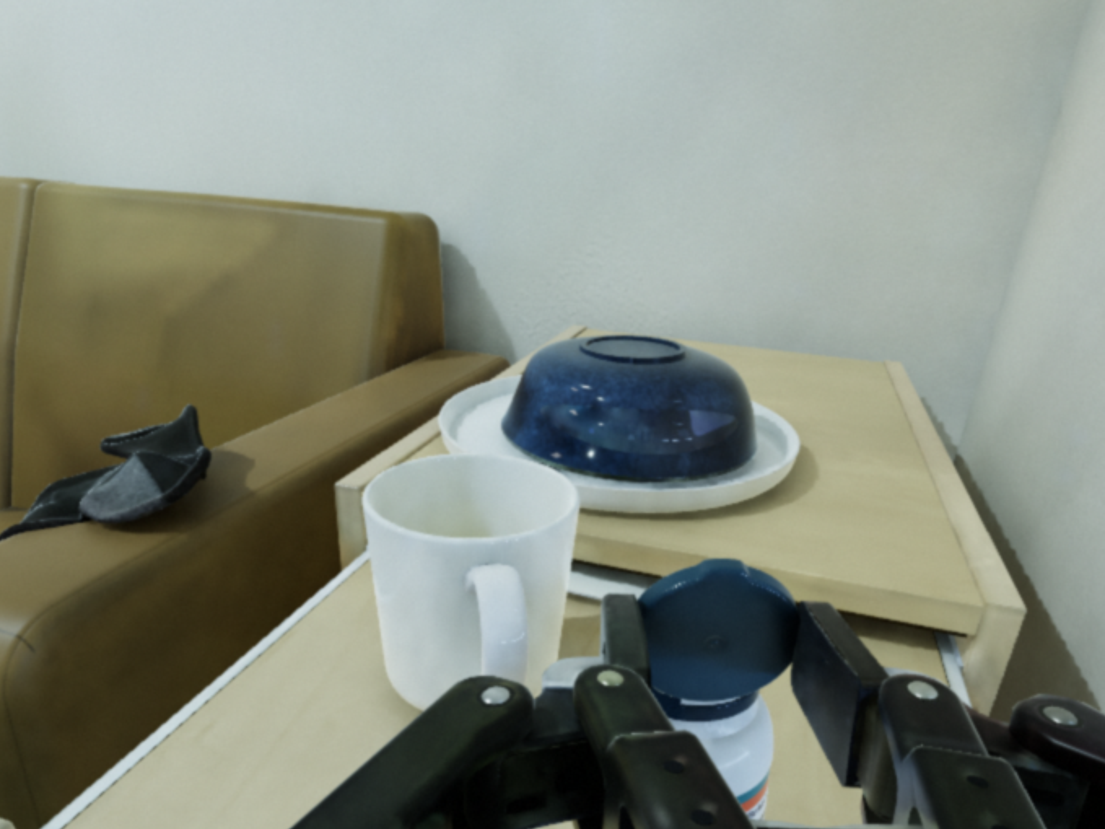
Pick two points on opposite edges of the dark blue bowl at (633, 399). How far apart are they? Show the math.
Actual span ≈ 17.0 cm
Opposite edges: (508, 409), (753, 409)
Span in pixels = 753 - 508 = 245 px
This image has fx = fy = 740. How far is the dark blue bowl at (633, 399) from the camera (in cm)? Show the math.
Distance from the camera = focal length × actual span / span in pixels = 740 × 17.0 / 245 = 51.3 cm
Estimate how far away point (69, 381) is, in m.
0.98
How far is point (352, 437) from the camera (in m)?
0.64
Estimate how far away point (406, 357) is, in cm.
90.7
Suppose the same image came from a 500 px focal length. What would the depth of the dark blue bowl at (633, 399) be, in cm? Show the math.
Distance from the camera = focal length × actual span / span in pixels = 500 × 17.0 / 245 = 34.7 cm
